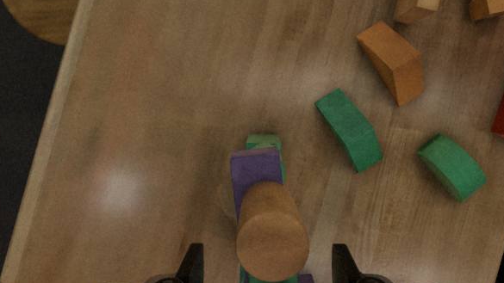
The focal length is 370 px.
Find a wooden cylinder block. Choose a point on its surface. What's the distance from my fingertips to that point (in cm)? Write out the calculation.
Where the fingertips would meet: at (268, 258), depth ~ 19.3 cm
Wooden cylinder block: at (287, 249), depth ~ 19.9 cm
Forward = object depth - fingertip depth = 19.9 - 19.3 = 0.6 cm
Right of the fingertips ~ 1.0 cm
Down from the fingertips ~ -0.2 cm
Distance = sqrt(forward**2 + right**2 + down**2) = sqrt(0.6**2 + 1.0**2 + (-0.2)**2) = 1.2 cm
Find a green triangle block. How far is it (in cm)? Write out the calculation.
Location: (341, 112)
Edges: (329, 92), (374, 164)
Apparent size = sqrt((374 - 329)**2 + (164 - 92)**2) = 85 px
Real size ~ 10.3 cm
Depth = focal length * real size / apparent size = 370 * 10.3 / 85 = 44.8 cm
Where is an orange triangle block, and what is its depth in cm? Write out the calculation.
Location: (375, 39)
Edges: (374, 24), (418, 95)
Apparent size = sqrt((418 - 374)**2 + (95 - 24)**2) = 84 px
Real size ~ 10.3 cm
Depth = focal length * real size / apparent size = 370 * 10.3 / 84 = 45.4 cm
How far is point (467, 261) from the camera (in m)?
0.462
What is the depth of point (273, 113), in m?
0.463
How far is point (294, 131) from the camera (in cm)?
46.3
